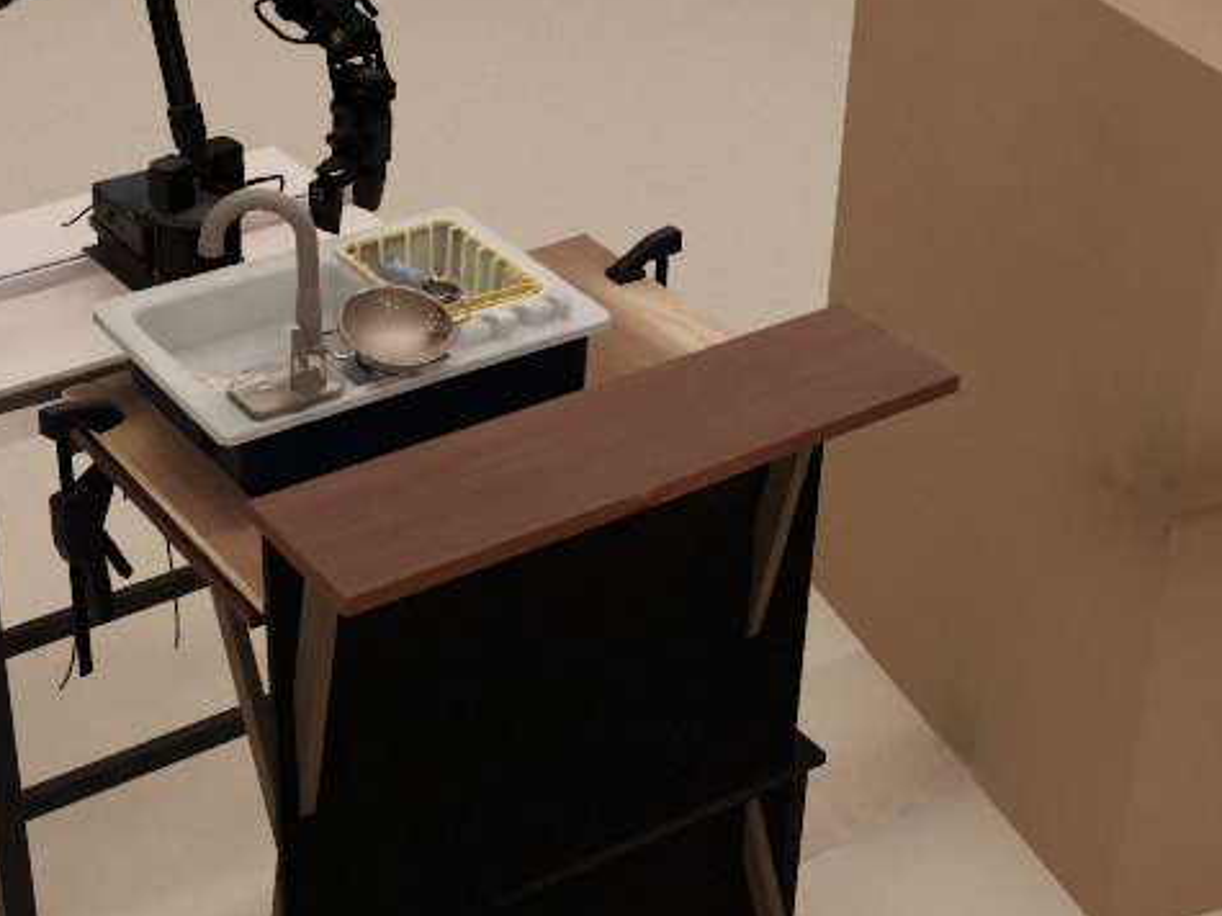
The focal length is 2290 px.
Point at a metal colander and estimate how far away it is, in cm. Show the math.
Location: (394, 338)
Edges: (366, 372), (418, 290)
Size in pixels = √((418 - 366)² + (372 - 290)²) = 97 px
Actual size ≈ 8.7 cm
Distance from the camera = focal length · actual size / size in pixels = 2290 · 8.7 / 97 = 205.4 cm
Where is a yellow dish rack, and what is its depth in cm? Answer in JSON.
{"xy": [520, 276], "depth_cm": 207.4}
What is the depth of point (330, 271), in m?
2.111
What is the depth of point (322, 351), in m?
1.874
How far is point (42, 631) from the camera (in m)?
2.721
